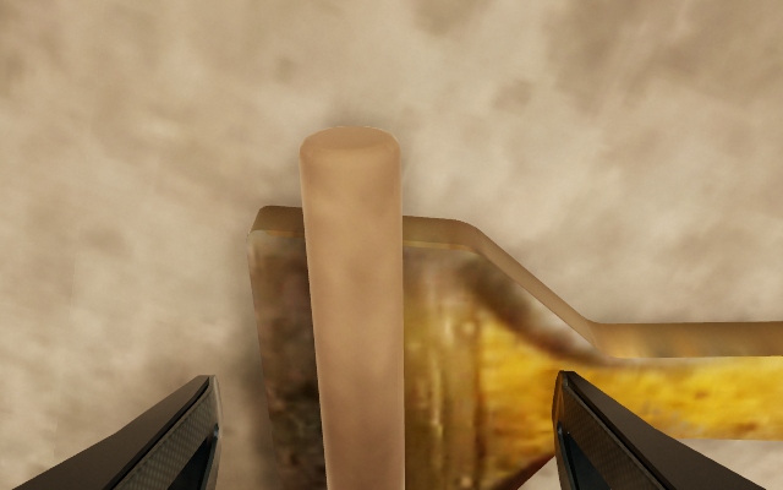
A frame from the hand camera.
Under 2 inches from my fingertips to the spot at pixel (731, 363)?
No
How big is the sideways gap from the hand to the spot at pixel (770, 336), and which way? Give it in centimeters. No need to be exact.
9 to the right
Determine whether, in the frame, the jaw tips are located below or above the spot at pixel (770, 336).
Below
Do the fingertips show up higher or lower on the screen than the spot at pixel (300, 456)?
Higher
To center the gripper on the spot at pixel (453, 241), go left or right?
right
